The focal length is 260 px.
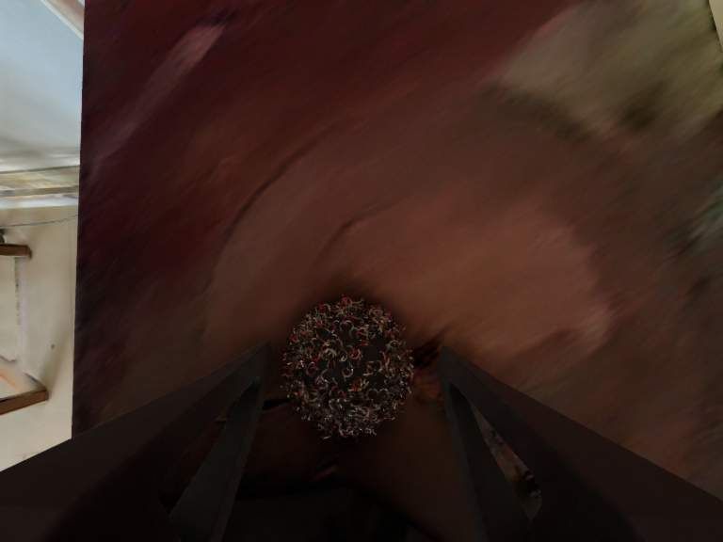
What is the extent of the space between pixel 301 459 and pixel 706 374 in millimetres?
203

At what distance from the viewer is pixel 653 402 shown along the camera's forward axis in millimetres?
128

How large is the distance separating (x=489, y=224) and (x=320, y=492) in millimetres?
150

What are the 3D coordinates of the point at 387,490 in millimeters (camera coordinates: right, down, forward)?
(12, 103, 122)

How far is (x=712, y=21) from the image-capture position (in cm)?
15.0

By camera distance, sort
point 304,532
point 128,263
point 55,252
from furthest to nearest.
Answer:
point 55,252, point 128,263, point 304,532

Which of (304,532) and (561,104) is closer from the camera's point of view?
(304,532)

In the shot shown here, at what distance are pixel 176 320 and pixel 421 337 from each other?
0.397ft

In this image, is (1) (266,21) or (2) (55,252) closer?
(1) (266,21)

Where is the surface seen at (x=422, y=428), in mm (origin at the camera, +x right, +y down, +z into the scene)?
(29, 75, 125)

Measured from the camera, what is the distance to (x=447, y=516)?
12.2cm

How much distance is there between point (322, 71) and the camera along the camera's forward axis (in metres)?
0.144

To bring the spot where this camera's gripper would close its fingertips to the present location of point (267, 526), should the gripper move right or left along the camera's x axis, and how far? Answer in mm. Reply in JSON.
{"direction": "left", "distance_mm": 35}

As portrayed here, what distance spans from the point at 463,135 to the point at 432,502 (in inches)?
7.21

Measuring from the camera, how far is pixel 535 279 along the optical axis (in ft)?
0.433

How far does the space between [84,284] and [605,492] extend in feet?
0.659

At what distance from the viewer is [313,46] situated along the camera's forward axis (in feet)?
0.476

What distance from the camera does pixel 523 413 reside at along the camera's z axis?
2.46 inches

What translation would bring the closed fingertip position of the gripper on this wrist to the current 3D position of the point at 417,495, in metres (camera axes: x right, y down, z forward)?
(0.029, 0.068, 0.008)

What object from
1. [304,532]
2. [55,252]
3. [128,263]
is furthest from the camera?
[55,252]

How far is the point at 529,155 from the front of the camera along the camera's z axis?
14.0 cm

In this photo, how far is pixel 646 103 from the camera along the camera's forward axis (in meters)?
0.145

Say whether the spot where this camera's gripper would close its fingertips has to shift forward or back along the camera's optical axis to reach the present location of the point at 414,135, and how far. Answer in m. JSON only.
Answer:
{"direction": "forward", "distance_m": 0.026}

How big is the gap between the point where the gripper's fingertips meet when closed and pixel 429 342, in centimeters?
3.8

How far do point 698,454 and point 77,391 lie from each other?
11.87 inches

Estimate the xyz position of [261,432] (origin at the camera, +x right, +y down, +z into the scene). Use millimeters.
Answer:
(-48, 77, 124)
